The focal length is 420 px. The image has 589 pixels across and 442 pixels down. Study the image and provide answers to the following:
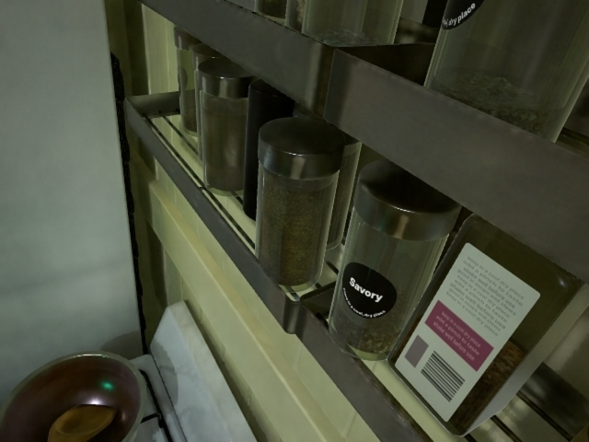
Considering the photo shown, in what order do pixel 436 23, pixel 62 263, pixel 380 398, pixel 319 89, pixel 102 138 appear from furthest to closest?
pixel 62 263
pixel 102 138
pixel 436 23
pixel 380 398
pixel 319 89

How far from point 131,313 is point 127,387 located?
0.17 m

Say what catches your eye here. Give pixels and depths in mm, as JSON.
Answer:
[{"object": "stove grate", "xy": [163, 423], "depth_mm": 657}, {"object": "spice jar", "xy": [301, 208], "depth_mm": 210}, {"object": "wooden spoon", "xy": [92, 419], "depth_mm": 597}]

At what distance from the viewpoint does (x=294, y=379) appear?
0.43 m

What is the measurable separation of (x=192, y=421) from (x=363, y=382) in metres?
0.52

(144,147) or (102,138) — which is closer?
(102,138)

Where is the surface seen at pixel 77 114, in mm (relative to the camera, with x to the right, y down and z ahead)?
(-273, -134, 527)

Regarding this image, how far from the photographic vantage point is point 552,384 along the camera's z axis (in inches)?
7.80

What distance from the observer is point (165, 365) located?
27.55 inches

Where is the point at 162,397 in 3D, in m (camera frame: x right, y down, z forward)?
(-0.219, 0.292, 0.693)

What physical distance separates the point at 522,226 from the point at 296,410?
1.225 feet

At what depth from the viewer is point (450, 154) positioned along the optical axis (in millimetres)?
117

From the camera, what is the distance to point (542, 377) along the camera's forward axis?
0.661ft

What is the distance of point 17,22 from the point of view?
1.459 ft

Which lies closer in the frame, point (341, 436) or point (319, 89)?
point (319, 89)

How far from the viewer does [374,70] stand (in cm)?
13.3

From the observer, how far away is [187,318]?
2.303 feet

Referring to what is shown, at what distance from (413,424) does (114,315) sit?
26.46 inches
